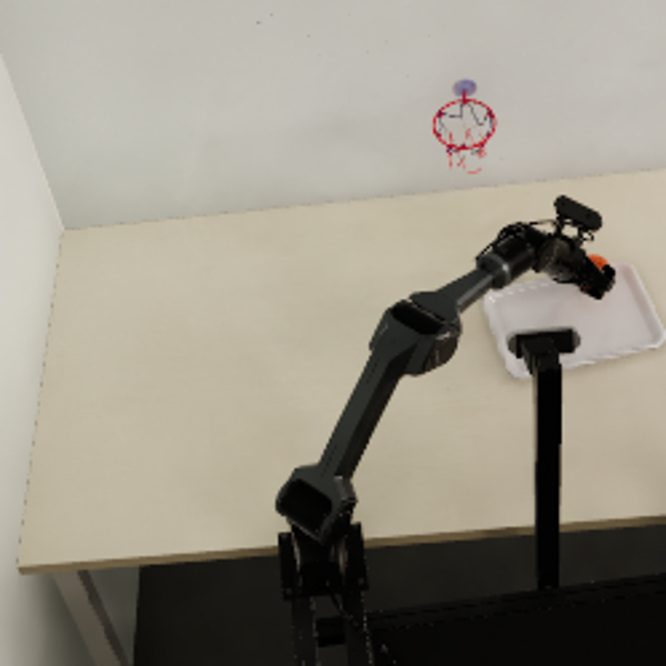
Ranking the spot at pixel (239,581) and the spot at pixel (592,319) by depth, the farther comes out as the spot at pixel (239,581).
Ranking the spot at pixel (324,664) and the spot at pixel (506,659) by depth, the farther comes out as the spot at pixel (324,664).
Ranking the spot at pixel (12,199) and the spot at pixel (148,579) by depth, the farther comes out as the spot at pixel (148,579).
